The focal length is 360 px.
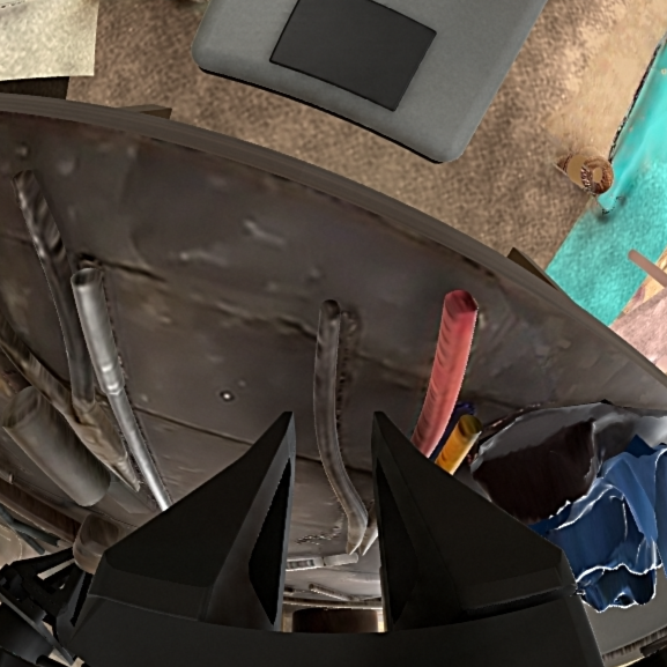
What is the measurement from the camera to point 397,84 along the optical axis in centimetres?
43.3

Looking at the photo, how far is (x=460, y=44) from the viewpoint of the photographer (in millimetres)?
393

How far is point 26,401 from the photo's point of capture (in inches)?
4.22

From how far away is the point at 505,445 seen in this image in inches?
5.35

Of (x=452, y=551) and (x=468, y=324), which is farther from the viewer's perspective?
(x=468, y=324)

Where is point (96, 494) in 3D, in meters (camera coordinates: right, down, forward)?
(-0.110, 0.073, 0.131)

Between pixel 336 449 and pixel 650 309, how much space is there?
903mm

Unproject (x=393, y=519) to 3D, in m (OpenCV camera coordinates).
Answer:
(0.017, 0.051, 0.090)

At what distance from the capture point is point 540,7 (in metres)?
0.341

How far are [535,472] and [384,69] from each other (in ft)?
1.714

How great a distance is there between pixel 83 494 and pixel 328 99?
54.6 cm

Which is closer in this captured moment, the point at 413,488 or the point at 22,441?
the point at 413,488

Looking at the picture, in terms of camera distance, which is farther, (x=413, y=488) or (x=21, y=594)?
(x=21, y=594)

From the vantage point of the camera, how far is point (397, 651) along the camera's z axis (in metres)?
0.030

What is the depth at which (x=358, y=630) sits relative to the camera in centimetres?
29.2

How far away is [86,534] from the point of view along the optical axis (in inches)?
6.61

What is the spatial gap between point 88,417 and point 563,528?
240mm

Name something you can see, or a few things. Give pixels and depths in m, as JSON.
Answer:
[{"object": "pliers", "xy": [323, 380], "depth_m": 0.104}]
